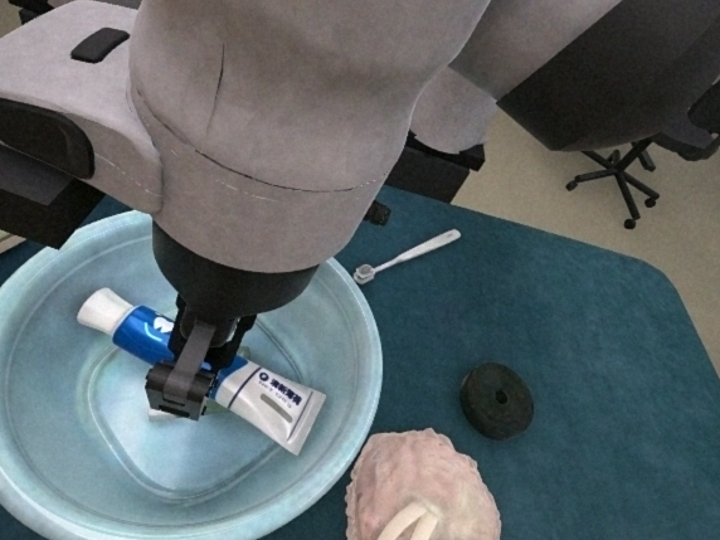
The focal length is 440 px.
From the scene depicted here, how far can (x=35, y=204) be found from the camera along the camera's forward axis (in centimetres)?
15.1

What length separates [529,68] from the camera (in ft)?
0.503

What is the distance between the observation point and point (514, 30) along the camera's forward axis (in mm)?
146

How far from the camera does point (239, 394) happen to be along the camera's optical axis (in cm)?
34.3

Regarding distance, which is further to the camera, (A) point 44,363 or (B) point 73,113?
(A) point 44,363

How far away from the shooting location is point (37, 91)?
0.136 metres

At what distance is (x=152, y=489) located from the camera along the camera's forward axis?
33.8 centimetres

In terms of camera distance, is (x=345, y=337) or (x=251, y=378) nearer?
(x=251, y=378)

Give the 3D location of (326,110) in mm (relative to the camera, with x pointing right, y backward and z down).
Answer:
(-8, -111, -40)

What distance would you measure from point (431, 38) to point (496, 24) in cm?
6.6

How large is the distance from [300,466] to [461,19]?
31.1 centimetres

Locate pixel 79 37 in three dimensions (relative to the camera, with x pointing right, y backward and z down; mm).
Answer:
(-91, -155, -76)

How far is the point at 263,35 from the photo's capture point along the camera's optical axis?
9.4cm

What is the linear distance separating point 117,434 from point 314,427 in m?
0.146

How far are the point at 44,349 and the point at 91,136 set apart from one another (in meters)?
0.256

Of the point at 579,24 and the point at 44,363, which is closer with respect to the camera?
the point at 579,24

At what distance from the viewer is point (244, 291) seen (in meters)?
0.184
